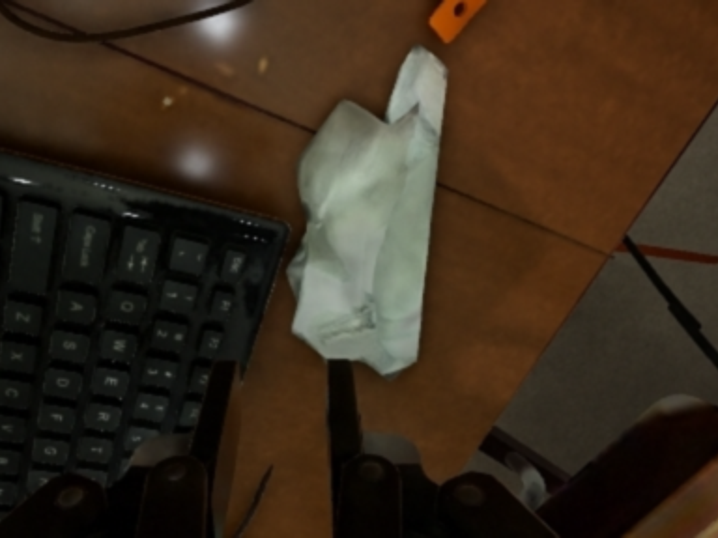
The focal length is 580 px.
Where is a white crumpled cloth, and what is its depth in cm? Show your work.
Pixel: (352, 210)
Edges: (301, 201), (431, 215)
Span in the image = sqrt((431 - 301)^2 + (215 - 201)^2) = 131 px
Real span: about 6.1 cm
Depth = focal length * real span / span in the image = 580 * 6.1 / 131 = 27.0 cm
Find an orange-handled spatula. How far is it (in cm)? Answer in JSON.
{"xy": [445, 12], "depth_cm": 22.8}
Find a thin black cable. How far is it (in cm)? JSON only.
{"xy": [156, 27], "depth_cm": 20.7}
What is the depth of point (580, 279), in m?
0.31
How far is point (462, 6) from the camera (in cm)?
23.7
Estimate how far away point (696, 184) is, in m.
1.25
